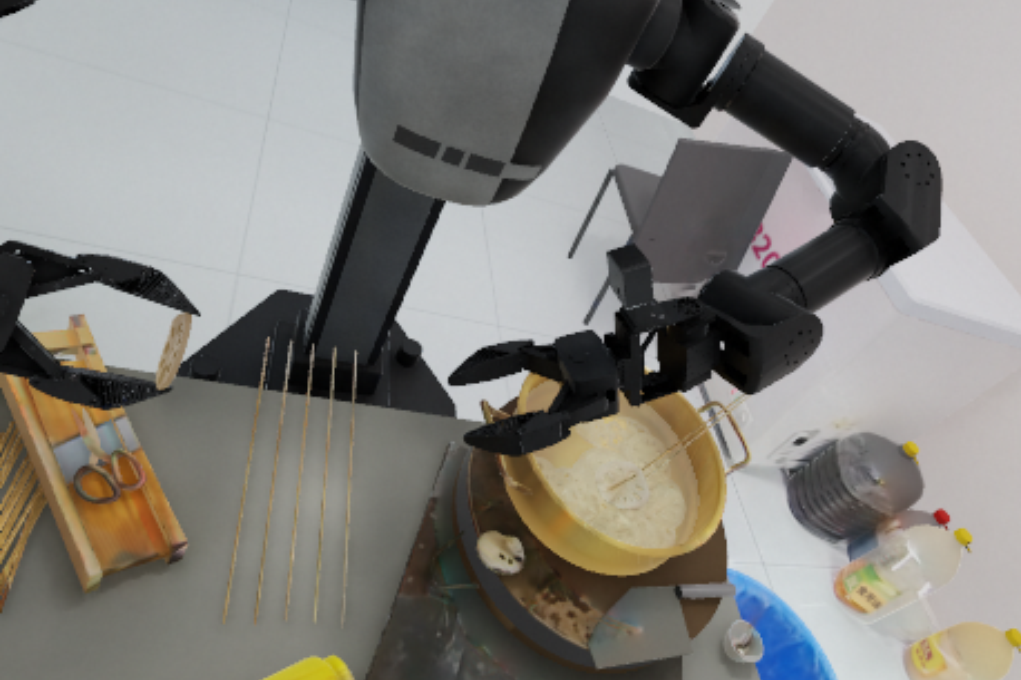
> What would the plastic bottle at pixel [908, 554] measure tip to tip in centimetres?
It comes to about 46.1 centimeters.
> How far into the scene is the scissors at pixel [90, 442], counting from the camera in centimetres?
It's roughly 72.3 centimeters from the lens.
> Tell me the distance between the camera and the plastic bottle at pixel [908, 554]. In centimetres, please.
I'd say 197.8 centimeters.
